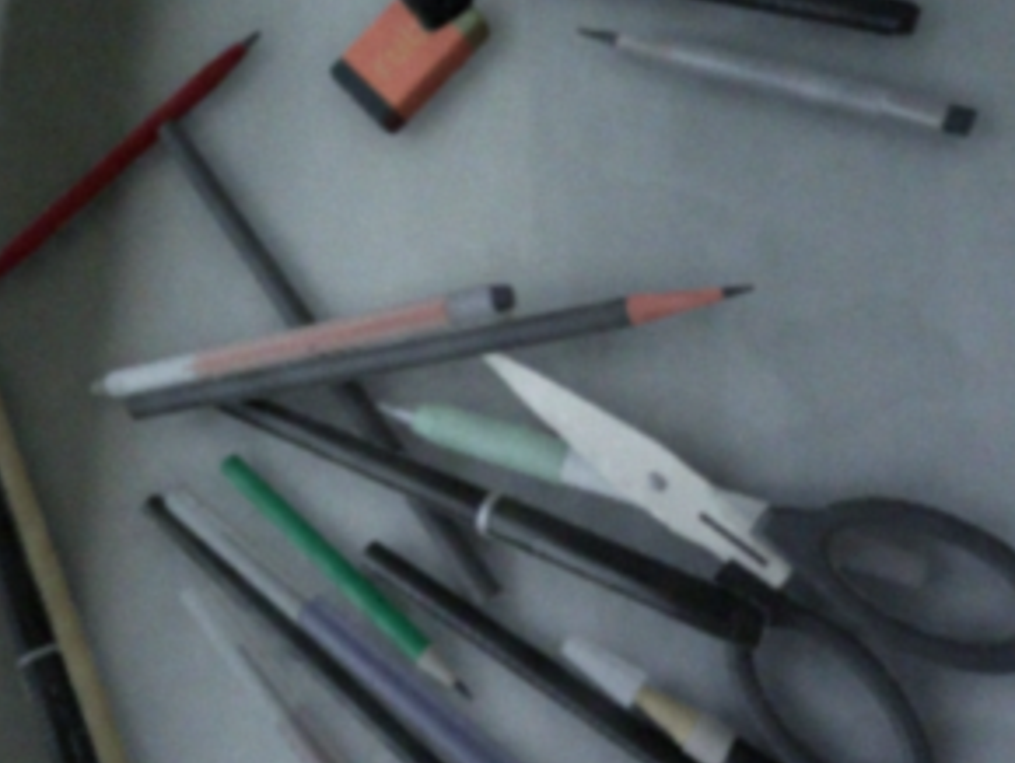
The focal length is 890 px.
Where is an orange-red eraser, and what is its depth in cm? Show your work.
Pixel: (414, 57)
Edge pixels: (378, 17), (444, 83)
Span in pixels = sqrt((444 - 378)^2 + (83 - 17)^2) = 93 px
True span: about 2.9 cm
Depth = focal length * true span / span in pixels = 890 * 2.9 / 93 = 27.8 cm
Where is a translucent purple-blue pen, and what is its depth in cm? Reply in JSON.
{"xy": [225, 537], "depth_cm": 24.2}
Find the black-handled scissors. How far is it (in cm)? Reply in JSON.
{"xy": [778, 526], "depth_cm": 19.1}
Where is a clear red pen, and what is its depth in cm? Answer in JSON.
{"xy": [372, 327], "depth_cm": 23.2}
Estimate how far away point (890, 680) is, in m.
0.18
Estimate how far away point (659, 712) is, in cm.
19.9
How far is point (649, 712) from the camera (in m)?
0.20
